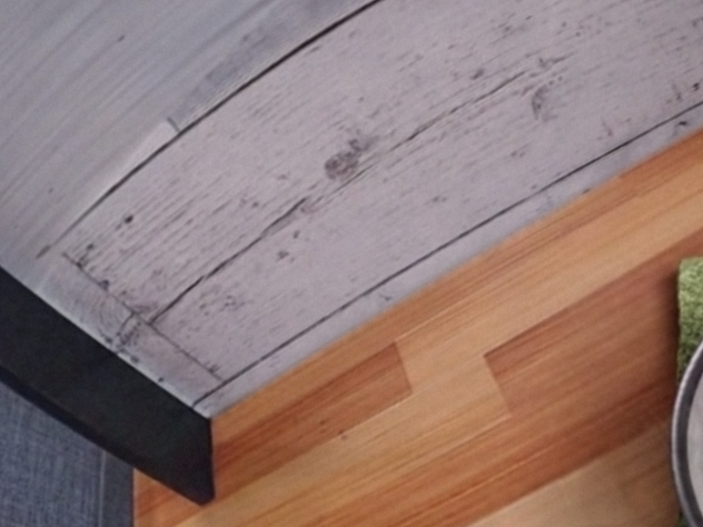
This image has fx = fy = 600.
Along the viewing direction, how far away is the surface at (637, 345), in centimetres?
18.5 centimetres, roughly.
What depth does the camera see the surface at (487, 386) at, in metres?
Somewhere near 0.209 metres.
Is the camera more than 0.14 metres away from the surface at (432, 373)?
yes
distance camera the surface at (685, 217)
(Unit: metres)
It's roughly 0.207 metres from the lens.
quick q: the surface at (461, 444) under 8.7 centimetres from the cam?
no
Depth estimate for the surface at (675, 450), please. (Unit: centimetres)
Roughly 12.0 centimetres.
